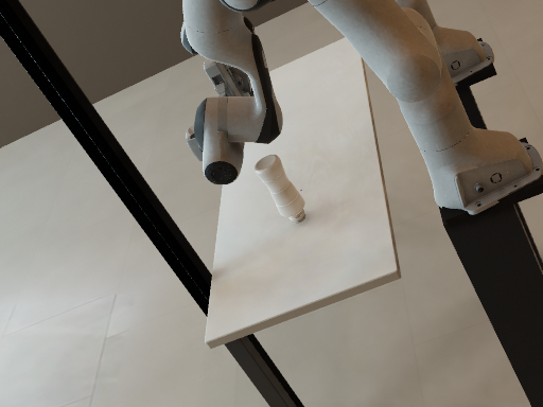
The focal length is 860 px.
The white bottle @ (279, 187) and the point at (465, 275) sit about 0.97 m from each other.
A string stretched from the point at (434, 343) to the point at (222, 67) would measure 1.07 m.
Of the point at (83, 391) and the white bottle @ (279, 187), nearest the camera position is the white bottle @ (279, 187).
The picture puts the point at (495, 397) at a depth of 2.27 m.
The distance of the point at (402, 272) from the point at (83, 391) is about 1.27 m.
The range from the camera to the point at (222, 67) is 2.05 m.
